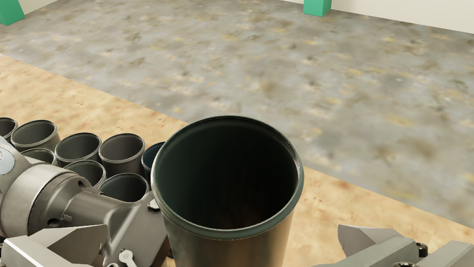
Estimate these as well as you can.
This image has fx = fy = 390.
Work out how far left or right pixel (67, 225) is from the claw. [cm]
To line the gripper up with pixel (67, 225), it needs to move 13.6 cm left.
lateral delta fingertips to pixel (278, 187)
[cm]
The off-center distance of pixel (278, 187) from the gripper centerline is 3.7 cm right.
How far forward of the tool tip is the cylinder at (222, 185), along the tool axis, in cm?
In the pointing direction, the distance still to close between the jaws and the cylinder at (222, 185) is 11.9 cm.
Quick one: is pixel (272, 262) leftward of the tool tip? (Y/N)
N
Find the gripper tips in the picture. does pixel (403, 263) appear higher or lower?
In the picture, pixel (403, 263) appears lower than the gripper tips.
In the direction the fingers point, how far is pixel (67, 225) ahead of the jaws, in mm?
The remaining forward travel before the fingers are even with pixel (67, 225) is 138 mm.
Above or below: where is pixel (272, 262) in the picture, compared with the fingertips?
Pixel (272, 262) appears below the fingertips in the picture.
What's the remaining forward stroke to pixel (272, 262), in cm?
Moving straight along its axis, the tool tip reaches the level of pixel (272, 262) after 5.6 cm.
